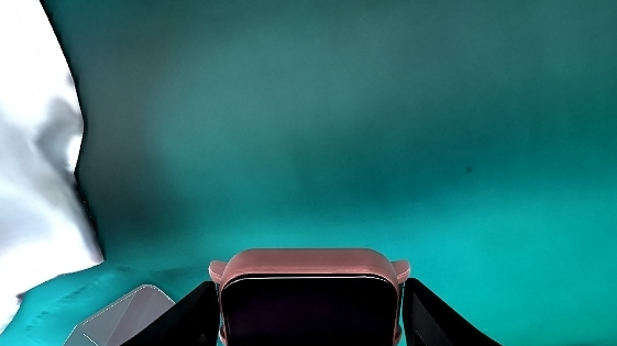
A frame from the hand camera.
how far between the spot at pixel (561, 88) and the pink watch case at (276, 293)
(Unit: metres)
approximately 0.133 metres
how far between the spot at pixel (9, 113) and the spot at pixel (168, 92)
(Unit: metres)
approximately 0.063 metres
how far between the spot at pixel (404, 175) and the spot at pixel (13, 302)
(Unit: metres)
approximately 0.203 metres
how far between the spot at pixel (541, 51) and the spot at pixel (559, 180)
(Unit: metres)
approximately 0.057 metres
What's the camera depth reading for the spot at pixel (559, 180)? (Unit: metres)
approximately 0.170 metres
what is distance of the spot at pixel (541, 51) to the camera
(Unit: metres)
approximately 0.146 metres
